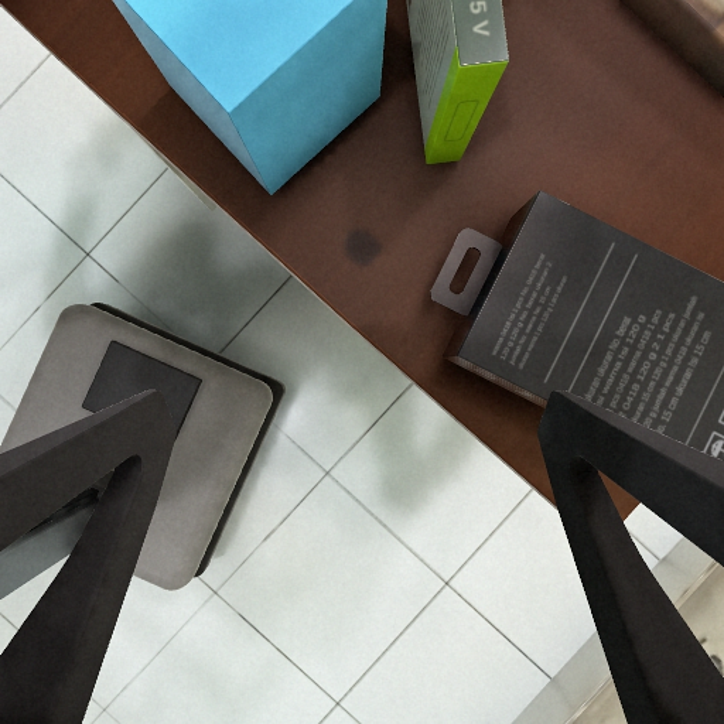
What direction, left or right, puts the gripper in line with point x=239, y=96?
Should be left.
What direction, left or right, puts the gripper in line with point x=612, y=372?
Should be right.
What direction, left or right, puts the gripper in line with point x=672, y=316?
Should be right.
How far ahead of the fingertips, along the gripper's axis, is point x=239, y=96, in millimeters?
Around 112 millimeters to go.
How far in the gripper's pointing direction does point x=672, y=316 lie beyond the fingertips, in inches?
3.9 inches.
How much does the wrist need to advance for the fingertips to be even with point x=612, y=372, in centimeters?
Estimated 8.2 centimeters.
